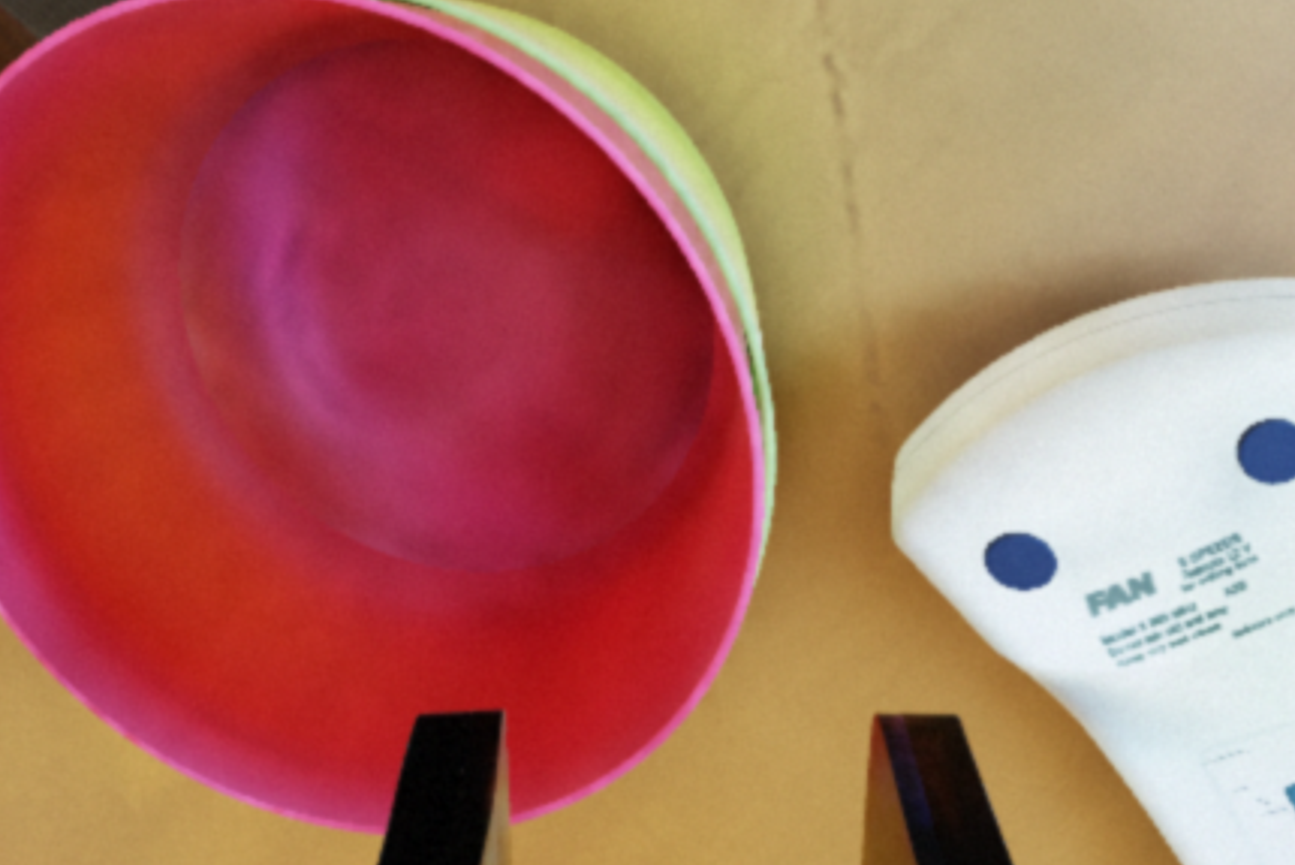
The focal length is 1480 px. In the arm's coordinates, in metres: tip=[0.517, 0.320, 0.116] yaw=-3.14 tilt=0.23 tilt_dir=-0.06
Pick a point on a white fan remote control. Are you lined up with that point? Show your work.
White fan remote control: at (1106, 459)
Going straight down, the gripper lands at: (826, 338)
Gap right in the image ≈ 0.039 m
Gap up in the image ≈ 0.002 m
Image right, in the arm's axes = (cos(yaw), sin(yaw)) = (cos(-3.14), sin(-3.14)) = (-1.000, -0.002)
Image up, in the arm's axes = (-sin(yaw), cos(yaw)) = (0.002, -1.000)
Move = gap right × image right + gap up × image up = 0.039 × (-1.000, -0.002) + 0.002 × (0.002, -1.000) = (-0.039, -0.002) m
New position = tip + move = (0.517, 0.320) + (-0.039, -0.002) = (0.478, 0.318) m
Distance to move = √((-0.039)² + (-0.002)²) = 0.039 m
Lined up (within 0.02 m)? 0.039 ≥ 0.02, so no
